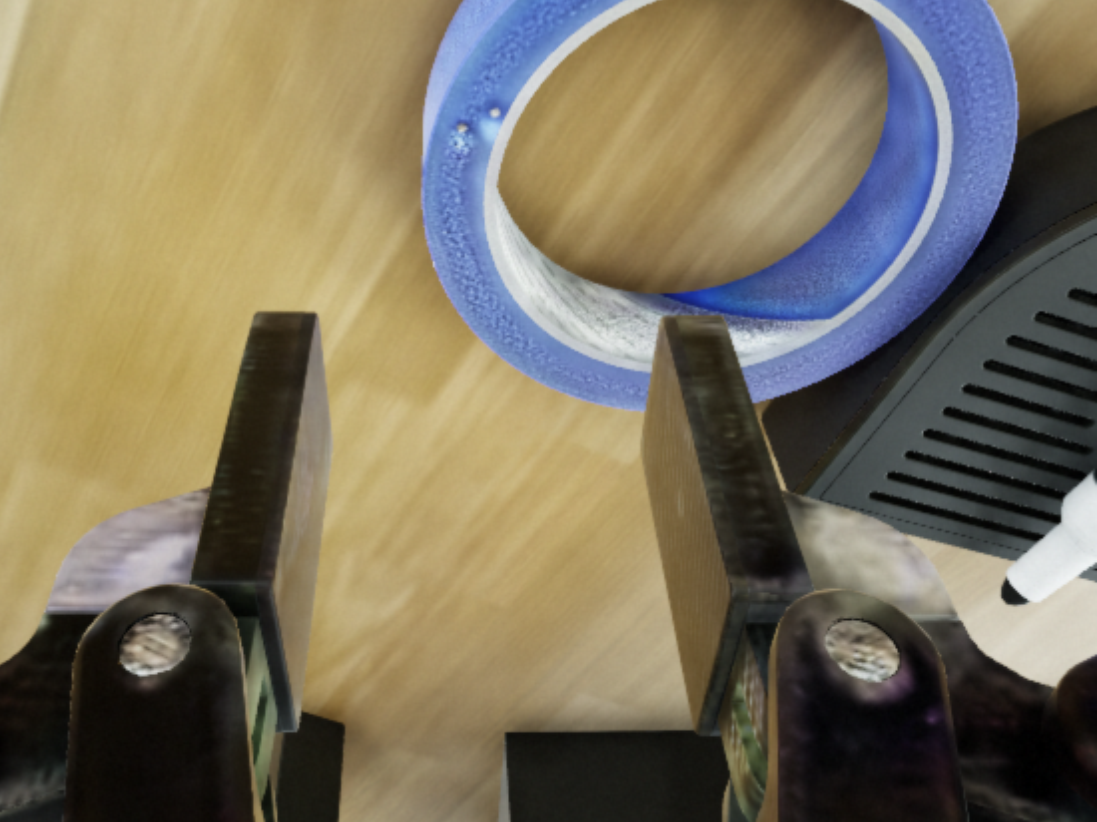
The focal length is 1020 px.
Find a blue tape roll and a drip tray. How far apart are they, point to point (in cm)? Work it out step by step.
Blue tape roll: pixel (924, 182), depth: about 18.1 cm
Drip tray: pixel (1040, 288), depth: about 18.5 cm
Offset across the image: about 2.9 cm
Depth offset = 18.5 - 18.1 = 0.4 cm
Distance = sqrt(offset across the image^2 + depth offset^2) = sqrt(2.9^2 + 0.4^2) = 2.9 cm
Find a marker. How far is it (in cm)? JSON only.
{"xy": [1052, 563], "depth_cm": 21.4}
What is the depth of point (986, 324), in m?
0.189
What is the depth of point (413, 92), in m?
0.192
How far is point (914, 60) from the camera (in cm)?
16.6
